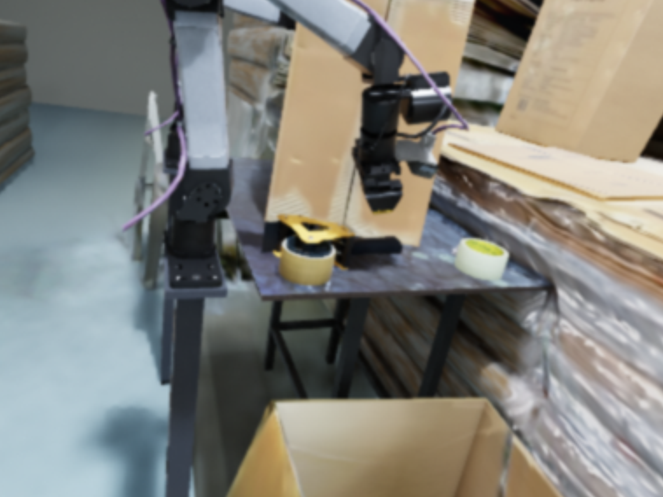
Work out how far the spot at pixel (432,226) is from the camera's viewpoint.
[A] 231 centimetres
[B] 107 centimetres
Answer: [B]
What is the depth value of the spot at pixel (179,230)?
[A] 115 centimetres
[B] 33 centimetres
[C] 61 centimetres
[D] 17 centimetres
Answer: [C]
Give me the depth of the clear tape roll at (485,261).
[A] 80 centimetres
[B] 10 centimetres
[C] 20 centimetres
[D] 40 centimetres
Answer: [A]
